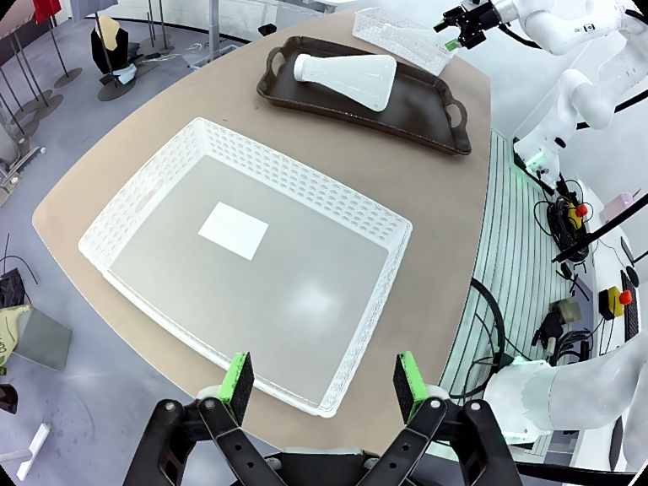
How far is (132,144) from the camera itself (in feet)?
1.041

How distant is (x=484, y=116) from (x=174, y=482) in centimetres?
81.7

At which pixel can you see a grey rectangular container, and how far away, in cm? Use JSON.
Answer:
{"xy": [36, 329], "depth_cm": 64.6}

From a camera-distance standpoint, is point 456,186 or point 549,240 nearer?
point 456,186

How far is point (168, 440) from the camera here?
0.076 metres

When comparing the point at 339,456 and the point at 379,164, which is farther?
the point at 379,164

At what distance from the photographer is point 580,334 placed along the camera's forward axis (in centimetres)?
48.9

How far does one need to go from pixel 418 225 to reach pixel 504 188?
0.543m

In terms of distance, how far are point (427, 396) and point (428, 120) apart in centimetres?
50.4

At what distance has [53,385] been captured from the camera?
702mm

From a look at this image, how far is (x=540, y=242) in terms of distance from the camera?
631 millimetres

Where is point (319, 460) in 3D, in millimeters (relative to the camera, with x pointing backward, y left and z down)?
(-77, 2, 80)

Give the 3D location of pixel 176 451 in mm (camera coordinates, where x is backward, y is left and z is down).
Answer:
(-87, 69, 98)

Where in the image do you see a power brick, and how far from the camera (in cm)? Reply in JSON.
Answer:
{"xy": [564, 307], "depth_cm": 50.3}

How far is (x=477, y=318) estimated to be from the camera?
0.481 m

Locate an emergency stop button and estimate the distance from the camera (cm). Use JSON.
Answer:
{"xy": [623, 300], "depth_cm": 41.6}

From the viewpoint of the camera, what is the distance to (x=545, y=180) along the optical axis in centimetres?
71.9

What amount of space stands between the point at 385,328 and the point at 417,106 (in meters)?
0.437

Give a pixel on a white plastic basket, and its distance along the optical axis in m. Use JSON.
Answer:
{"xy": [209, 269], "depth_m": 0.199}

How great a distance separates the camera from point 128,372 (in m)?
0.868

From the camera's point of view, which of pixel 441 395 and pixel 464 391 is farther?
pixel 464 391

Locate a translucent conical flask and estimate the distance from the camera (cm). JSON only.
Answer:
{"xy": [370, 78], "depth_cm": 36.2}
